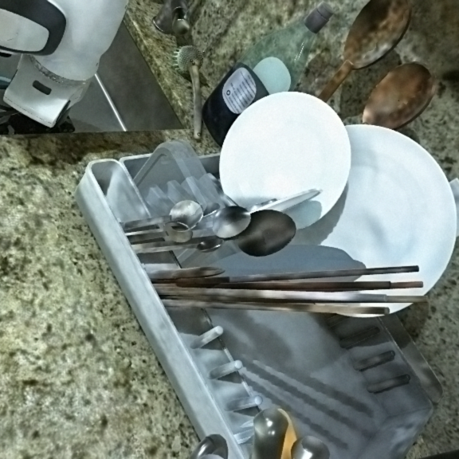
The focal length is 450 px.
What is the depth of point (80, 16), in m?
0.481
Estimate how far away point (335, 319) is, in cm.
70.1
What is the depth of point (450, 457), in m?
0.498
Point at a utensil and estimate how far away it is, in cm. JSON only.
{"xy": [269, 446], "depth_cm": 26.4}
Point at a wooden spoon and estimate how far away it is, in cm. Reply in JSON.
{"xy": [375, 42], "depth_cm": 62.1}
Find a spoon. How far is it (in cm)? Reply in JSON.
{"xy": [227, 220], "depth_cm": 42.4}
